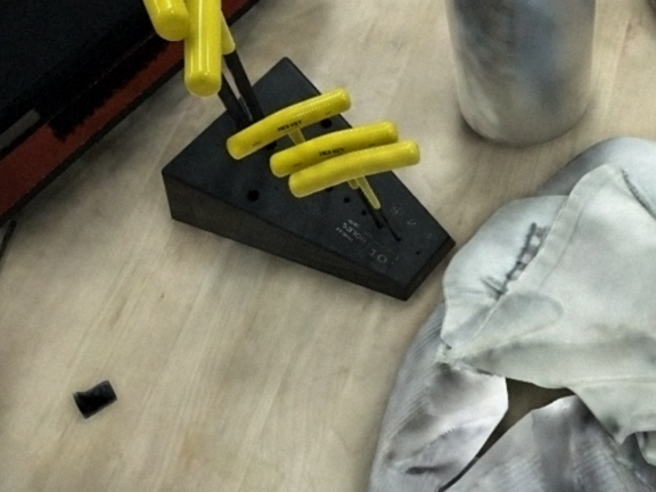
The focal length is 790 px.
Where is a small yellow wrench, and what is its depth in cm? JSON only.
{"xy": [288, 115], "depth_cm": 46.7}
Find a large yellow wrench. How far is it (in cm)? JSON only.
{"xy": [199, 41], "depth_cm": 42.3}
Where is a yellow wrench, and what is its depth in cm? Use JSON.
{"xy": [391, 158], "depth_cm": 45.5}
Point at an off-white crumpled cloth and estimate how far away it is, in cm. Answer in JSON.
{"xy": [574, 285], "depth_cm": 49.5}
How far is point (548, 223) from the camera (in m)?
0.51
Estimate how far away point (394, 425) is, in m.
0.47
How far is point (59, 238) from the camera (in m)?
0.60
